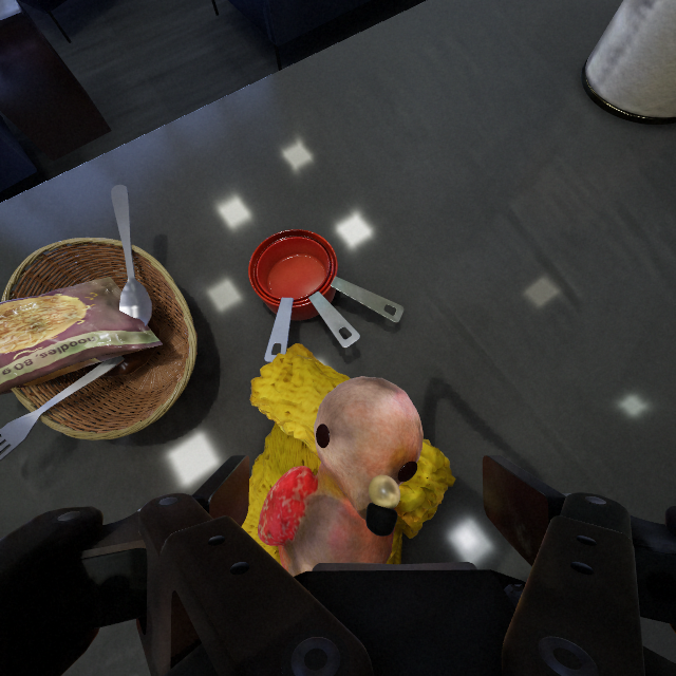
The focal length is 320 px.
The segment joining the spot at 578,337 and the steel fork at 13,429 has a length of 54.4 cm.
The segment joining the spot at 302,663 and the steel spoon at 139,306 has a length of 35.8 cm.
The segment joining the pink plush toy at 306,525 and the snack packet at 35,346 has a length of 28.1 cm.
The segment joining the measuring cup at 320,302 and the spot at 644,459 has a length of 34.2 cm.
The segment joining the spot at 66,644 and the paper towel holder at 585,81 has a length of 71.3 cm.
The segment joining the spot at 343,475 and the spot at 455,332 has a length of 22.3 cm.
The estimated depth of the paper towel holder at 585,81 from the camera is 46.4 cm.
The camera sees the snack packet at 35,346 at a depth of 28.6 cm.
